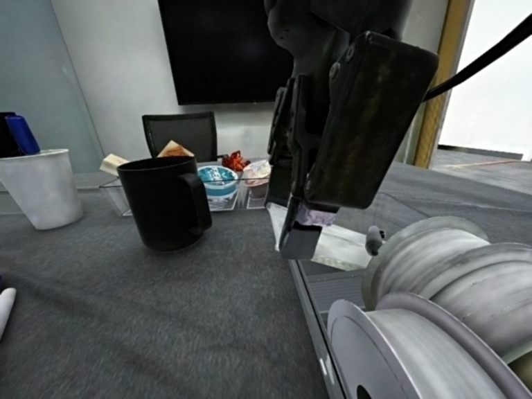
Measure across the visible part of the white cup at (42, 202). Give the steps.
Real size ~ 11.6 cm
Opposite edges: (31, 155), (49, 229)
Apparent size = sqrt((49 - 31)**2 + (229 - 155)**2) = 76 px
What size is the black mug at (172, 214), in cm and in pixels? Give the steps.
Real size ~ 12.5 cm
Opposite edges: (154, 157), (183, 249)
Apparent size = sqrt((183 - 154)**2 + (249 - 157)**2) = 96 px
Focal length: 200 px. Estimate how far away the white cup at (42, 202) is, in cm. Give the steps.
Depth = focal length * real size / apparent size = 200 * 11.6 / 76 = 30.5 cm
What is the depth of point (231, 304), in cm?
16.9
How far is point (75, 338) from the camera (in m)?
0.147
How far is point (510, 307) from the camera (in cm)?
7.2
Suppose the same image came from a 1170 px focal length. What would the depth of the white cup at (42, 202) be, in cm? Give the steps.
Depth = focal length * real size / apparent size = 1170 * 11.6 / 76 = 178.6 cm
